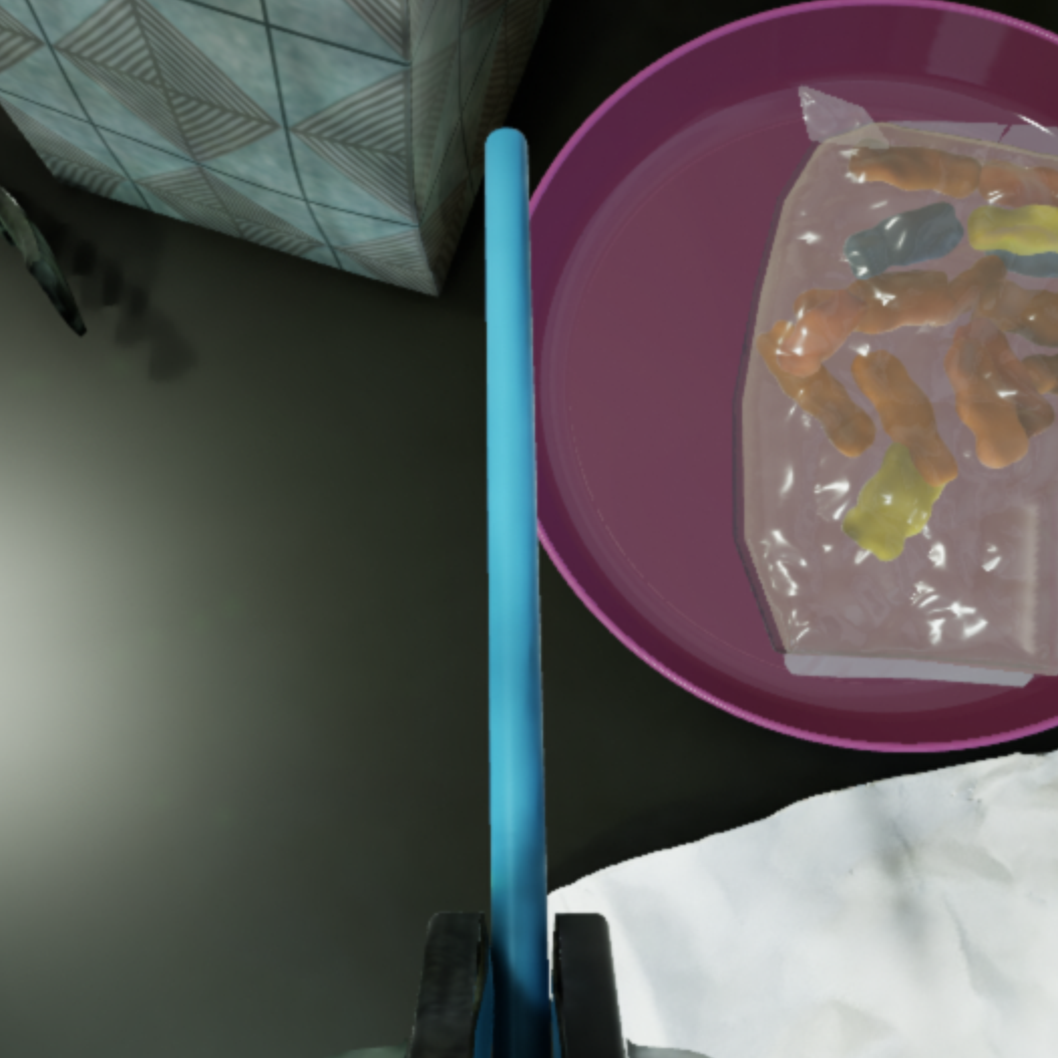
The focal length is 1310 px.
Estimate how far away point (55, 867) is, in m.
0.314
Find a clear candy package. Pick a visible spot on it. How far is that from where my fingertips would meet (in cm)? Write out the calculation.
Where the fingertips would meet: pixel (521, 978), depth ≈ 17.3 cm
Clear candy package: pixel (948, 393), depth ≈ 30.5 cm
Ahead = object depth - fingertip depth = 30.5 - 17.3 = 13.2 cm
Right of the fingertips ≈ 9.9 cm
Down from the fingertips ≈ -10.3 cm
Total distance = sqrt(ahead^2 + right^2 + down^2) = sqrt(13.2^2 + 9.9^2 + (-10.3)^2) = 19.5 cm
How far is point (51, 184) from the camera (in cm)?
34.5
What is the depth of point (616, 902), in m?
0.287
